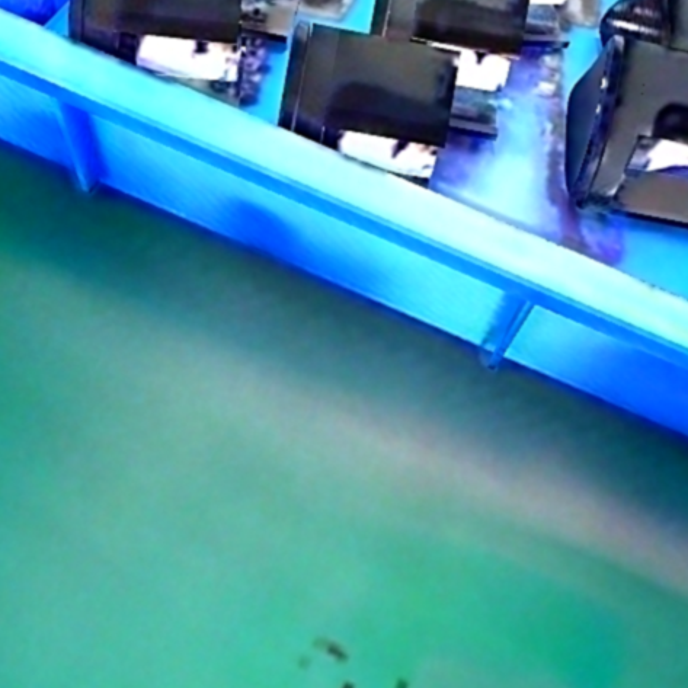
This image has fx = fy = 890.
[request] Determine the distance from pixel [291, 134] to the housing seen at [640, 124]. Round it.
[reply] approximately 13 cm
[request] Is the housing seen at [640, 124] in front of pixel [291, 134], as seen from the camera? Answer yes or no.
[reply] no
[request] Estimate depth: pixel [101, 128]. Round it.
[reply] approximately 29 cm
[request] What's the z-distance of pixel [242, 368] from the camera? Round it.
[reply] approximately 30 cm
